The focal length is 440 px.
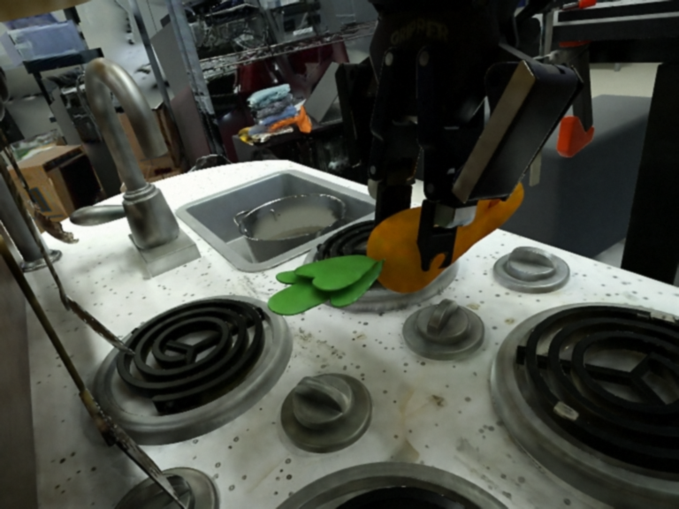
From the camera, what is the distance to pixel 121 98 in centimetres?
33.1

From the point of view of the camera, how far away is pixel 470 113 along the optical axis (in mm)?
201

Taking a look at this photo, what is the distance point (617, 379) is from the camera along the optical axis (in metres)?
0.22

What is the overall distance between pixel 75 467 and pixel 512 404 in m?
0.24

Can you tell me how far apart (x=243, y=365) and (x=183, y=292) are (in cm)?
14.9

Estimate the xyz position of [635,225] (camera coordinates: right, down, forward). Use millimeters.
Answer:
(426, -41, 627)

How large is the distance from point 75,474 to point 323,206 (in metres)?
0.40

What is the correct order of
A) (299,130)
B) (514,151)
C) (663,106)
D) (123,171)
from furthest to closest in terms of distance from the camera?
(299,130) > (663,106) > (123,171) > (514,151)

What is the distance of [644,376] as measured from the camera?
22.3 cm

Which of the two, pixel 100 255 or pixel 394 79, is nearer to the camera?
pixel 394 79

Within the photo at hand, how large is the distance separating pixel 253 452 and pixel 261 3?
181.6cm

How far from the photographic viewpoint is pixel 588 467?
0.613 ft

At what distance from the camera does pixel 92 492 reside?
0.745 feet

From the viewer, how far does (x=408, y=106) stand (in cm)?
21.4

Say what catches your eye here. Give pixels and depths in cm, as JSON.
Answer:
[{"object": "tap lever", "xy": [90, 215], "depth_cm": 44.9}, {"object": "orange carrot", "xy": [400, 273], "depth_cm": 22.4}, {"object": "tap spout", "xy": [132, 98], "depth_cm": 33.1}, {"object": "hob knob", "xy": [444, 319], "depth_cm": 27.8}]

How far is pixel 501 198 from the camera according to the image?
0.20 metres

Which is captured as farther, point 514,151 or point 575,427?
point 575,427

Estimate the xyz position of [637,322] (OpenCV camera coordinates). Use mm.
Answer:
(169, 39, 246)
